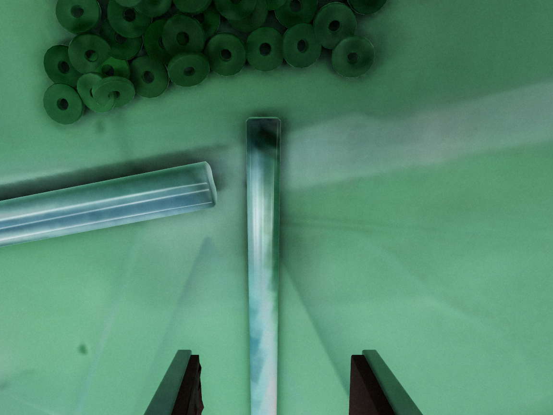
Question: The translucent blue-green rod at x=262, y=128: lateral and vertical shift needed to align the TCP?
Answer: It needs 0.004 m left and 0.065 m up.

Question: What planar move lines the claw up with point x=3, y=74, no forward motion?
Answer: Translate 0.069 m left and 0.079 m up.

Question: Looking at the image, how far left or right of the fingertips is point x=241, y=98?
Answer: It comes to 0.009 m left.

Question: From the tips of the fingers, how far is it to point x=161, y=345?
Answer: Point x=161, y=345 is 0.051 m away.

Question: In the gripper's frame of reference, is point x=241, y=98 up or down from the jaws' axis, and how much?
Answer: 0.073 m up relative to the gripper axis.

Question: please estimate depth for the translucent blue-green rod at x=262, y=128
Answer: 0.114 m.

